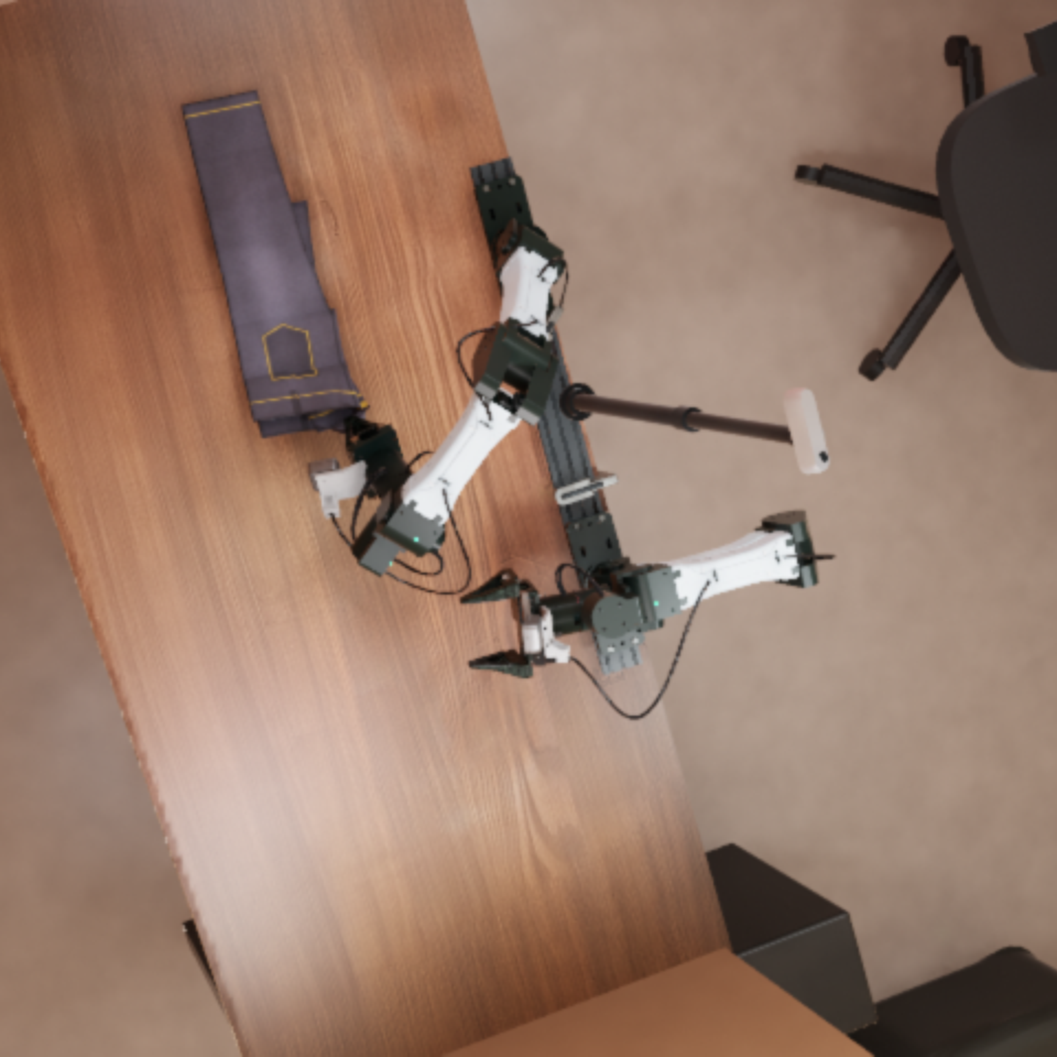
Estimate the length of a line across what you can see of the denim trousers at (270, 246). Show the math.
Real span ≈ 46.8 cm
Opposite edges: (235, 95), (314, 429)
Span in pixels = sqrt((314 - 235)^2 + (429 - 95)^2) = 343 px
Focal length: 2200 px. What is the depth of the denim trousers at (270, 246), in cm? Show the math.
Distance from the camera = focal length * real span / span in pixels = 2200 * 46.8 / 343 = 300.2 cm
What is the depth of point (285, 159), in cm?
302.8
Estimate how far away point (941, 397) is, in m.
4.091
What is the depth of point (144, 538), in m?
3.031
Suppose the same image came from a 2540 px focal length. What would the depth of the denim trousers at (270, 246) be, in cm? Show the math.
Distance from the camera = focal length * real span / span in pixels = 2540 * 46.8 / 343 = 346.6 cm
